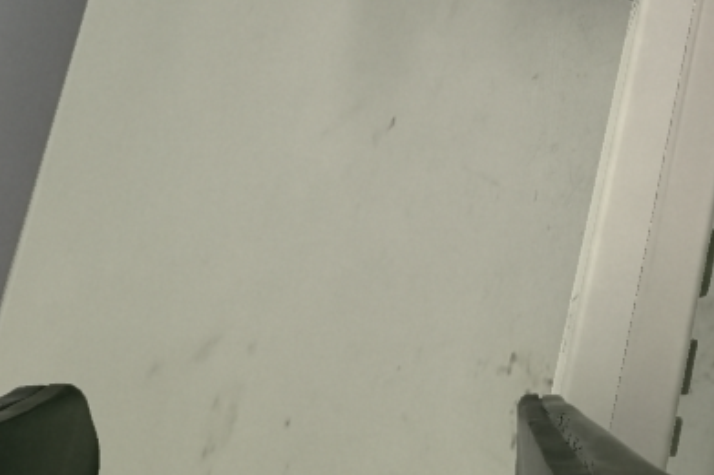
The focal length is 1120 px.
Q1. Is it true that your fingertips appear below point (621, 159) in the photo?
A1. yes

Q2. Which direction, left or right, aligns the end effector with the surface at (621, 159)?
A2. right

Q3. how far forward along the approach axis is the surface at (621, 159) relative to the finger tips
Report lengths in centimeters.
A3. 6.5

